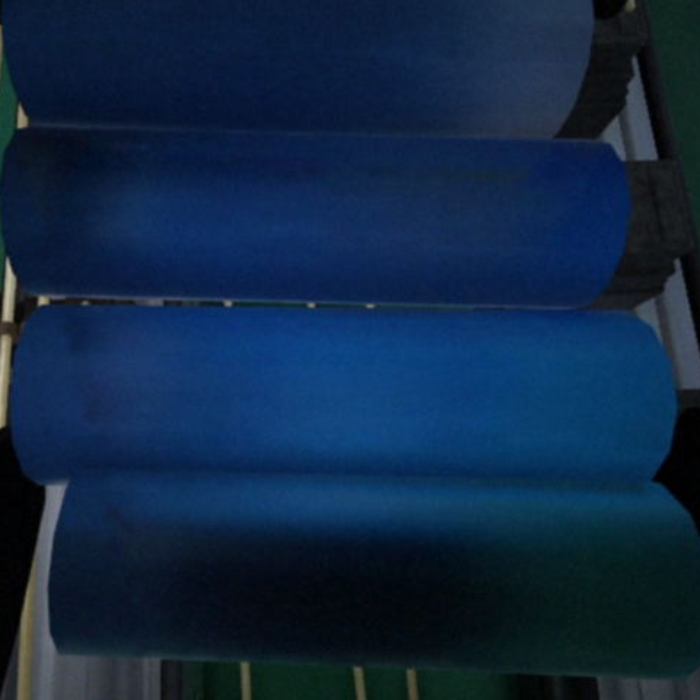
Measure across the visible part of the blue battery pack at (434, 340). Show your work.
Real span ~ 7.9 cm
Endpoints: (18, 340), (659, 340)
Span in the image = 659 - 18 = 641 px
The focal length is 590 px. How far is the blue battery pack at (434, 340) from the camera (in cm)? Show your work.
Depth = focal length * real span / span in the image = 590 * 7.9 / 641 = 7.3 cm
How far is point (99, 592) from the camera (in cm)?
6.5
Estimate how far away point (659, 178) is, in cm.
16.4
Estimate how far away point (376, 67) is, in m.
0.085
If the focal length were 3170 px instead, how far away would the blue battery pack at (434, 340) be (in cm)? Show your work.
Depth = focal length * real span / span in the image = 3170 * 7.9 / 641 = 39.1 cm
